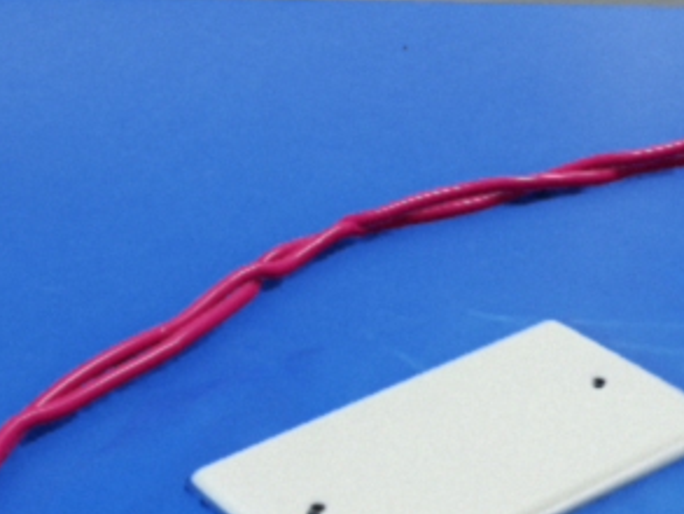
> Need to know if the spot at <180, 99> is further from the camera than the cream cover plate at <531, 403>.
Yes.
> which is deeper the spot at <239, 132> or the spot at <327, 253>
spot at <239, 132>
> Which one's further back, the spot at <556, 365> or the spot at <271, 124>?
spot at <271, 124>
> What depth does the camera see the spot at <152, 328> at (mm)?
495
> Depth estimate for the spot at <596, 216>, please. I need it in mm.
553
